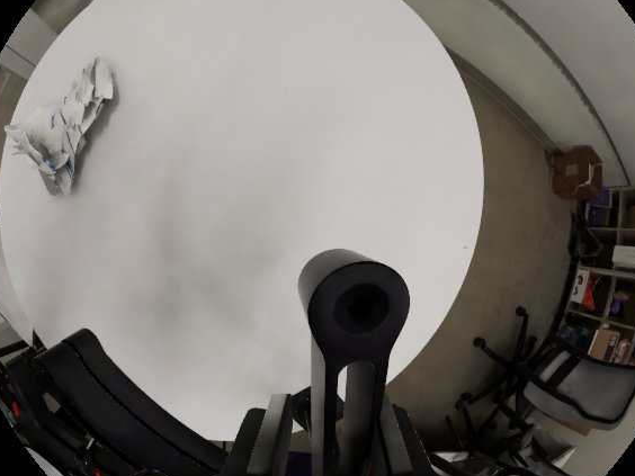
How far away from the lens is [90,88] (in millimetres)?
186

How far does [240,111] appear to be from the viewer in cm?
27.9

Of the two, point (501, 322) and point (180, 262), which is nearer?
point (180, 262)

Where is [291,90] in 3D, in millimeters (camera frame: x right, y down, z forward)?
(-35, -186, 286)

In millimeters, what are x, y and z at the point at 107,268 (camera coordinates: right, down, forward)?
(-283, 43, 262)

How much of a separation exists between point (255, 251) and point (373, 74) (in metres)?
0.29

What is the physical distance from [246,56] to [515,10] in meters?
1.20

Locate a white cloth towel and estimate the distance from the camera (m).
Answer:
(51,143), 0.206 m

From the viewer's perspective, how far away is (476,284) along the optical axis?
1170 millimetres

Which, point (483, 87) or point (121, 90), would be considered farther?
point (483, 87)

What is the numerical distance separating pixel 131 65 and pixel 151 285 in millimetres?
318

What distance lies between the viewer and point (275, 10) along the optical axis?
0.27 m

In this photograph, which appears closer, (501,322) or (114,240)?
(114,240)

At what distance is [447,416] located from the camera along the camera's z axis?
1.21 m

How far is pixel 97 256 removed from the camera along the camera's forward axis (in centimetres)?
25.8

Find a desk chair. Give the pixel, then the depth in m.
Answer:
[559,374], 0.725 m

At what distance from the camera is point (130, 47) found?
0.784ft

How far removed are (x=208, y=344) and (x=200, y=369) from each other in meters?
0.04

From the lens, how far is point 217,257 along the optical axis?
0.941ft
